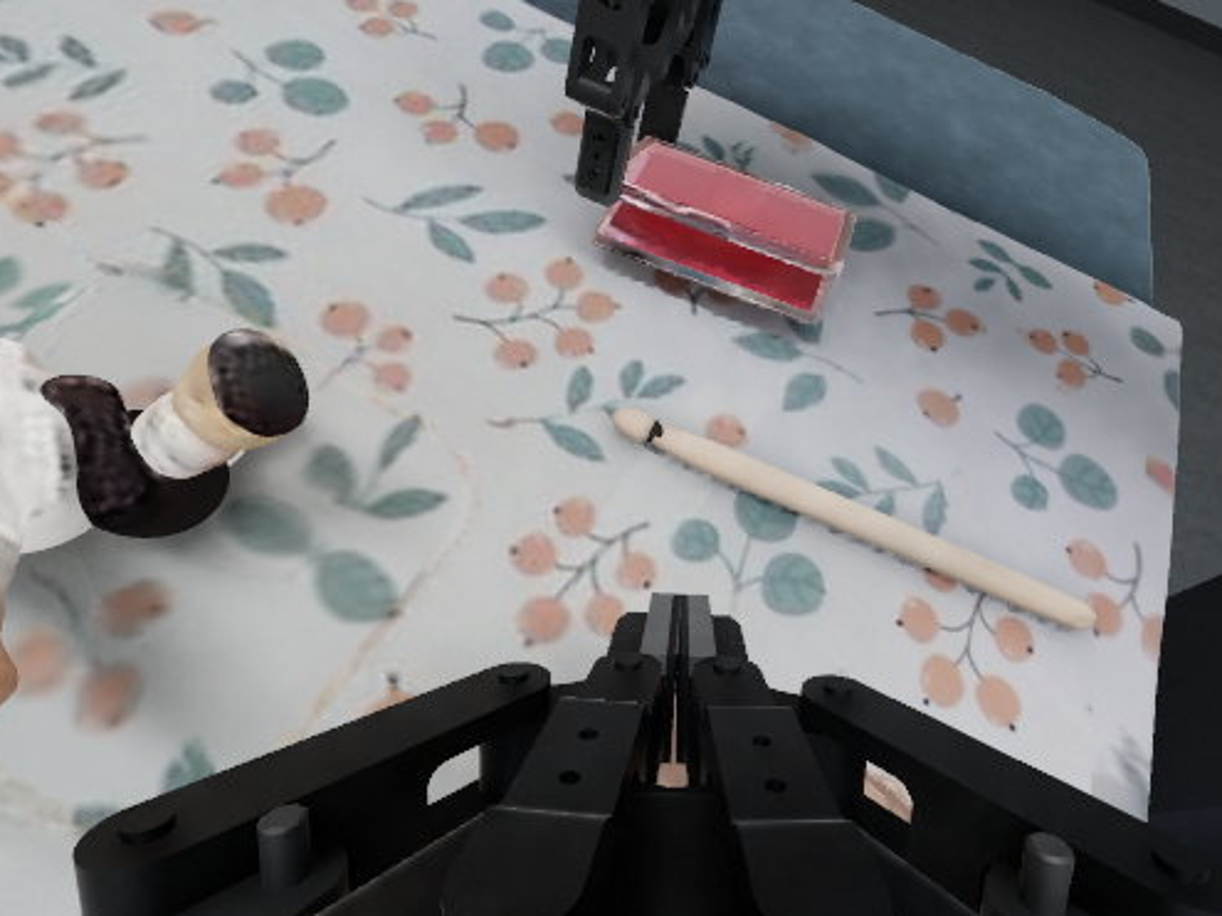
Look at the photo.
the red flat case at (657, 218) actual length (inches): 4.5
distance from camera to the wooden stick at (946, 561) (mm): 307
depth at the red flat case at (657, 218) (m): 0.359
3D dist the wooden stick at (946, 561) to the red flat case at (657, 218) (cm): 23.2
